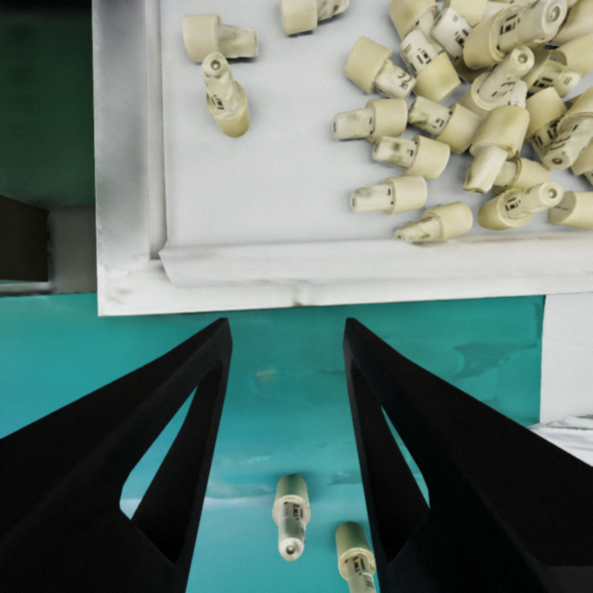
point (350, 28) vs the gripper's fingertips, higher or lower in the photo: higher
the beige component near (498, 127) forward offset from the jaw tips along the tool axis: 0.083 m
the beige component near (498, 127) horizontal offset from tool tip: right: 0.105 m
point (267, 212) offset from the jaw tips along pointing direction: 0.091 m
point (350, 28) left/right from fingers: right: 0.037 m
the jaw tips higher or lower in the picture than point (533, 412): higher
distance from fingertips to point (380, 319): 0.093 m
